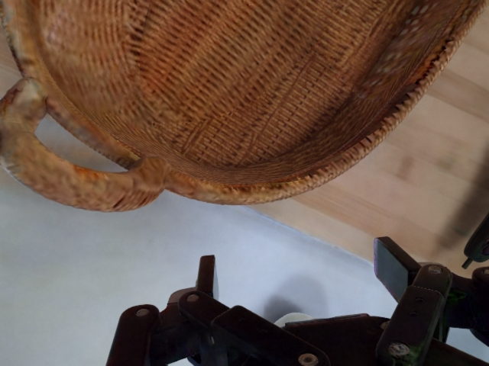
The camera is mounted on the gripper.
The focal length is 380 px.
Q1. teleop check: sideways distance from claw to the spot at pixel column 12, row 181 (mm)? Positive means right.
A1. -212

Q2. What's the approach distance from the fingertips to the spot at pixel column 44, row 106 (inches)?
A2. 1.8

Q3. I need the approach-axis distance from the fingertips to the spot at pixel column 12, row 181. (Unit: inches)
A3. 4.9

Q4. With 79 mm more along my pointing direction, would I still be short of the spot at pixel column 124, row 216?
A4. Yes.

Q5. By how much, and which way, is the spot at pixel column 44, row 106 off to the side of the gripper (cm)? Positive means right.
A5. -14.3

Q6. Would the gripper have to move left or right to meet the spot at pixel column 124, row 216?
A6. left

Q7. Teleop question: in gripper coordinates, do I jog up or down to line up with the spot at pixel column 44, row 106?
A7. up

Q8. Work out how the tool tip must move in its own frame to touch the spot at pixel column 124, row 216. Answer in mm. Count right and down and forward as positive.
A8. (-121, 18, 118)

